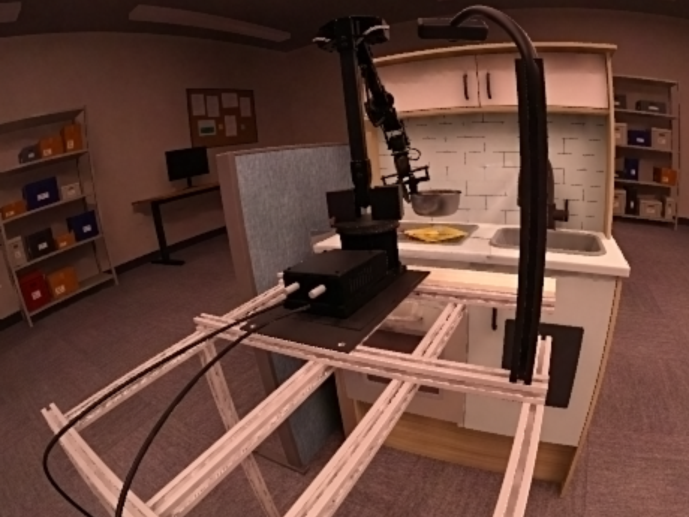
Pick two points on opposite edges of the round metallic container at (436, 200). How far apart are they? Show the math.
True span: about 10.4 cm
Opposite edges: (410, 203), (459, 203)
Span in the image = 459 - 410 = 49 px
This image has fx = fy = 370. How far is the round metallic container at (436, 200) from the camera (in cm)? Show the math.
Depth = focal length * true span / span in the image = 370 * 10.4 / 49 = 78.5 cm
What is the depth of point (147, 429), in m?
1.154
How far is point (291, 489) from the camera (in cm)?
93.1
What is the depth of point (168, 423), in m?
1.193
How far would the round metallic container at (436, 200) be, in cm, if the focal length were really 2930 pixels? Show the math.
Depth = focal length * true span / span in the image = 2930 * 10.4 / 49 = 621.9 cm
